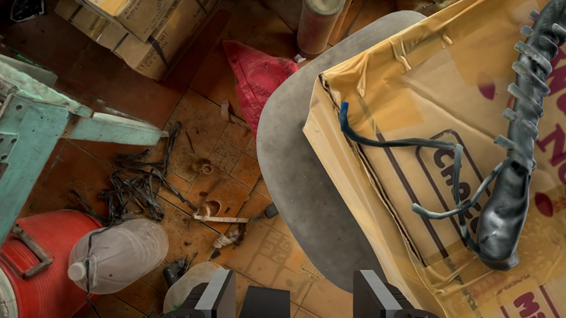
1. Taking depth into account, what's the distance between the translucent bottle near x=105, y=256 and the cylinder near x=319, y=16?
Roughly 792mm.
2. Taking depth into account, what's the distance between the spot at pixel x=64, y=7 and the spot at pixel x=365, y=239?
Roughly 1034mm.
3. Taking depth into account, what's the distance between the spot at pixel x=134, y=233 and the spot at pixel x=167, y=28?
Roughly 600mm.
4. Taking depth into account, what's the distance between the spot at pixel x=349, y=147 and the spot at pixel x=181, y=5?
Roughly 979mm.
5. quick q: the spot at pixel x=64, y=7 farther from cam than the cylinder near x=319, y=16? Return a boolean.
True
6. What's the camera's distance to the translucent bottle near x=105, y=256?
I'd estimate 911mm.
